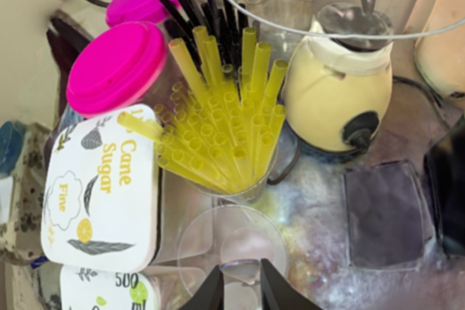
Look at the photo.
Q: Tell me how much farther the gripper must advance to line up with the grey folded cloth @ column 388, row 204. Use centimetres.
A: about 18.3 centimetres
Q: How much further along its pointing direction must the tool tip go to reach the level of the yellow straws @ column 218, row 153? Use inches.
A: about 2.5 inches
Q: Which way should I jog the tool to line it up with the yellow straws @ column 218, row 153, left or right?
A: left
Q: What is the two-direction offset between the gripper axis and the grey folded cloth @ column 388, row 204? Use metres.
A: 0.226 metres right, 0.066 metres down
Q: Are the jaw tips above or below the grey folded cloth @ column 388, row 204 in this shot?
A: below
